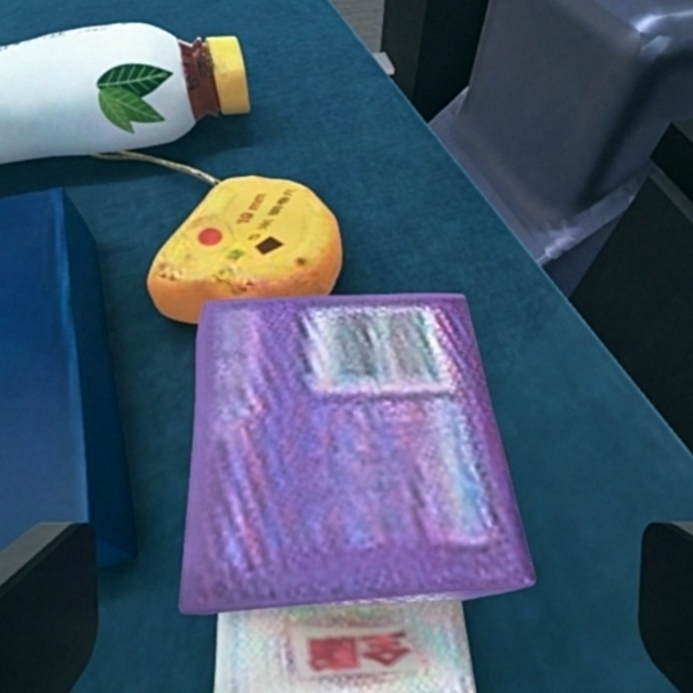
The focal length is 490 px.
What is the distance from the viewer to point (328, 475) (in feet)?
0.329

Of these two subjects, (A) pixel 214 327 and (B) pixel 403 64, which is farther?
(B) pixel 403 64

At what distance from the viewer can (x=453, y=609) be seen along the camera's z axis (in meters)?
0.130

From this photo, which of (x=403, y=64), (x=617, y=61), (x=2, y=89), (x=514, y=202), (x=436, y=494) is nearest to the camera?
(x=436, y=494)

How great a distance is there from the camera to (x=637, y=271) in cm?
31.4

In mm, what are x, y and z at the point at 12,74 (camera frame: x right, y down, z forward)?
(-166, -135, 233)

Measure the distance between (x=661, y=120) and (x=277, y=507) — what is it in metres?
0.439

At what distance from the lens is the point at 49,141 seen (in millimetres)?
252

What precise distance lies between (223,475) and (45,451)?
0.280 ft

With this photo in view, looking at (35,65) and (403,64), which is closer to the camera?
(35,65)

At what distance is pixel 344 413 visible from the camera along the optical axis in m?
0.108

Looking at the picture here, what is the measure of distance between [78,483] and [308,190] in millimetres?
151

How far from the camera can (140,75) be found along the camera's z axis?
0.243 metres

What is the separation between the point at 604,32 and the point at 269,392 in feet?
1.300

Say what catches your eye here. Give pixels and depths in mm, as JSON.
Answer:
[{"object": "dark blue box", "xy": [41, 386], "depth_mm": 161}, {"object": "small purple box", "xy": [307, 500], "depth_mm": 97}, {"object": "yellow tape measure", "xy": [204, 258], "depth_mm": 196}]

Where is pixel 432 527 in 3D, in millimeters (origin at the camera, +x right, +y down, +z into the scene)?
(16, 35, 96)

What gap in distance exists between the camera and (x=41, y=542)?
2.52 inches

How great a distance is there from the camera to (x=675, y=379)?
0.301 metres
